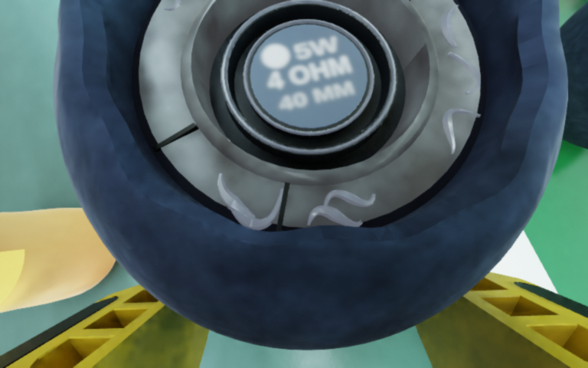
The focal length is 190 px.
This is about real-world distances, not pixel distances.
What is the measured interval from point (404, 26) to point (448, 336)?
8.7cm

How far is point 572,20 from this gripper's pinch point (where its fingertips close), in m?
0.25

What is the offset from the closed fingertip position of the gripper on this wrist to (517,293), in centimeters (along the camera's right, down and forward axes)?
(5.7, -0.9, -3.8)

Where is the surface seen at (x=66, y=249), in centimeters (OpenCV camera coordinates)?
(-11.5, 3.3, 9.8)

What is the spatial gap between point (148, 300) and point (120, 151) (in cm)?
7.1

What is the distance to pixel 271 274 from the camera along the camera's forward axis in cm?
2.2

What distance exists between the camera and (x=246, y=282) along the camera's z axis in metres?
0.02

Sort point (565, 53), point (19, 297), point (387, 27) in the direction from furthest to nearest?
point (565, 53) > point (19, 297) > point (387, 27)

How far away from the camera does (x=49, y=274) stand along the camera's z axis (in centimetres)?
9.2

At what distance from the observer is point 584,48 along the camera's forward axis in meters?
0.12

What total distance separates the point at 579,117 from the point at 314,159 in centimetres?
22.1

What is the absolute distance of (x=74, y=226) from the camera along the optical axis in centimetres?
10.5

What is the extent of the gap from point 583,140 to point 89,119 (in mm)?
271

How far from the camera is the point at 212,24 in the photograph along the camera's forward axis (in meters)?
0.04

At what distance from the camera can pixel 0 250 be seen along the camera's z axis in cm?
7.7

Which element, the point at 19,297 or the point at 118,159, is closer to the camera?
the point at 118,159

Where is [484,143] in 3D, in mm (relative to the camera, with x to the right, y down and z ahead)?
(31, -7, 32)

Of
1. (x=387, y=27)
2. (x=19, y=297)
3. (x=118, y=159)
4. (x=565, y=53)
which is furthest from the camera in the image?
(x=565, y=53)

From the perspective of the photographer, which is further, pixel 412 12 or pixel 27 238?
pixel 27 238

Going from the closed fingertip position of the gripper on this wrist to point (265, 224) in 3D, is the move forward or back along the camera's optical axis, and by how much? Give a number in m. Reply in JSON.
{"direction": "back", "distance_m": 0.062}

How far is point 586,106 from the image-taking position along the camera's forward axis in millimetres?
129

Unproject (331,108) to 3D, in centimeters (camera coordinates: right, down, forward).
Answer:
(0.8, -1.6, 4.0)

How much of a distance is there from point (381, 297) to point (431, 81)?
1.50 inches

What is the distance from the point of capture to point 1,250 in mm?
77

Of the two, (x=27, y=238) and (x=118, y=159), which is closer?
(x=118, y=159)

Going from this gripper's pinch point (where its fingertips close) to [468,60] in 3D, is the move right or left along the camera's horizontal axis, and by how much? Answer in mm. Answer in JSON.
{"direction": "right", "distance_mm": 28}

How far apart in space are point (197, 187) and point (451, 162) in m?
0.04
